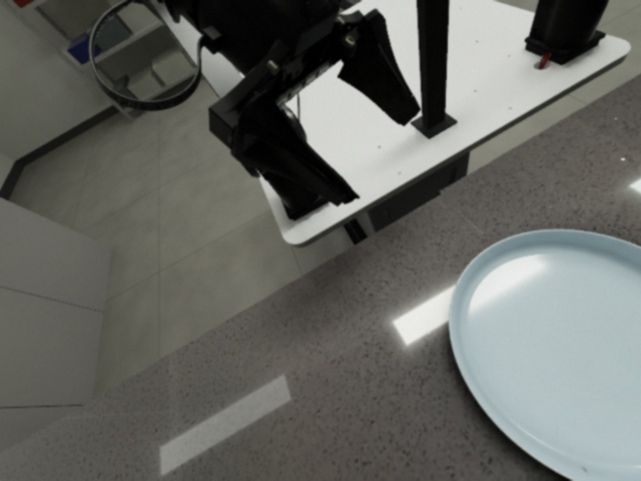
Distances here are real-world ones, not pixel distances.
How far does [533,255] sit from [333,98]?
1.839ft

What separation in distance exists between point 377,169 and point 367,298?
29.0 cm

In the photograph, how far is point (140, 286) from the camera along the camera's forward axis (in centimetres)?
166.9

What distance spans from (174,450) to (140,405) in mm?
66

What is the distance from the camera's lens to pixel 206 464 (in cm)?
23.7

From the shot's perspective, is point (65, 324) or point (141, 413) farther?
point (65, 324)

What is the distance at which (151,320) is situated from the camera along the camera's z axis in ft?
4.94

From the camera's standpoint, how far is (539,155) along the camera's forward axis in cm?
25.8

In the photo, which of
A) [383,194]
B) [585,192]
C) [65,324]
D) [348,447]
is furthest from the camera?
[65,324]

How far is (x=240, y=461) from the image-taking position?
22.8 centimetres

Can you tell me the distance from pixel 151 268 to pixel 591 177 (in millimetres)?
1963

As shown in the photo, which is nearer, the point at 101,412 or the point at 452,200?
the point at 452,200

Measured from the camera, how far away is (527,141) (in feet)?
0.89

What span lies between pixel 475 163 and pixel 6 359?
86.69 inches

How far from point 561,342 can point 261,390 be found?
0.25 m

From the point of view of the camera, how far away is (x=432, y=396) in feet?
0.65

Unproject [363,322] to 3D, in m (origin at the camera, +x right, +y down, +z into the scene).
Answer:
(0.041, 0.076, 0.245)

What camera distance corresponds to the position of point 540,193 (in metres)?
0.24

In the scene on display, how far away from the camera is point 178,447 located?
0.25 metres

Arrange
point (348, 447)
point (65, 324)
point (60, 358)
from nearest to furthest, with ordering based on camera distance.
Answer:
point (348, 447), point (60, 358), point (65, 324)

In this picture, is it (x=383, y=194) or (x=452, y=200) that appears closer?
(x=452, y=200)

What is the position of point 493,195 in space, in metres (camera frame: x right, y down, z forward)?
(0.177, -0.045, 0.256)

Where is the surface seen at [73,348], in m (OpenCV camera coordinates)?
(-1.208, 0.534, 1.437)
